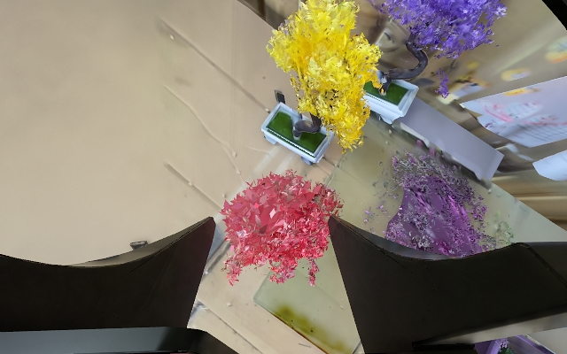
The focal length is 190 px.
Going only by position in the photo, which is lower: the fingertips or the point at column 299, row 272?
the point at column 299, row 272
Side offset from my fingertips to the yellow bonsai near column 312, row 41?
3.4 cm to the right
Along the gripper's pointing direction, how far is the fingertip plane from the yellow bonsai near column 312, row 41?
9.4 cm
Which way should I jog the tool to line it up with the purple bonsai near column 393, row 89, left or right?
right
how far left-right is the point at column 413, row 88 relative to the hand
23.2 cm to the right
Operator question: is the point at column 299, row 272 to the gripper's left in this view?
no
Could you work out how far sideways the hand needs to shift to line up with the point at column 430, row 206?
24.7 cm to the right
